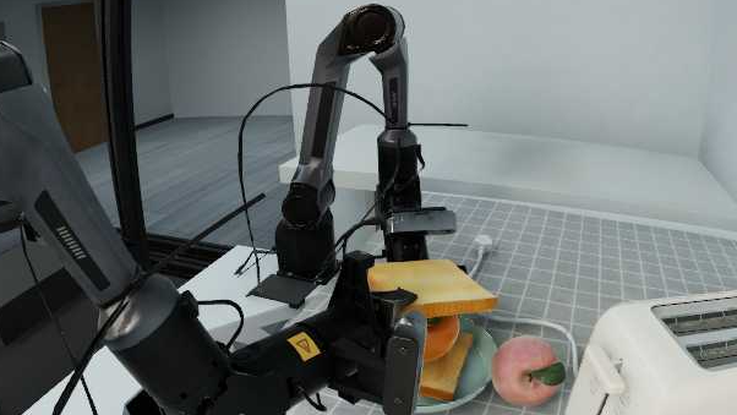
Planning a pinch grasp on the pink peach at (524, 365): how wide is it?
73mm
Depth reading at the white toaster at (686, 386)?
281mm
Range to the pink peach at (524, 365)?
466mm
